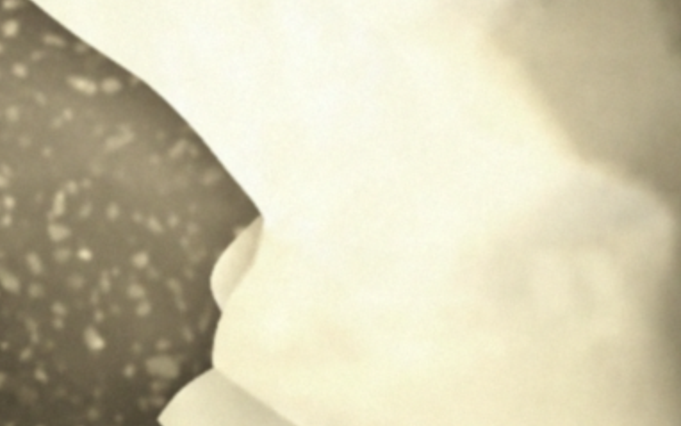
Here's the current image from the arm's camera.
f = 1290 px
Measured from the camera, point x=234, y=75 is 13.5 cm away.
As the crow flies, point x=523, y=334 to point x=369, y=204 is 1.9 cm.
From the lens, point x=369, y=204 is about 12.1 cm away.
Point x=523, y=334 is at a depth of 12.1 cm.
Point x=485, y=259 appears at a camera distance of 11.9 cm.
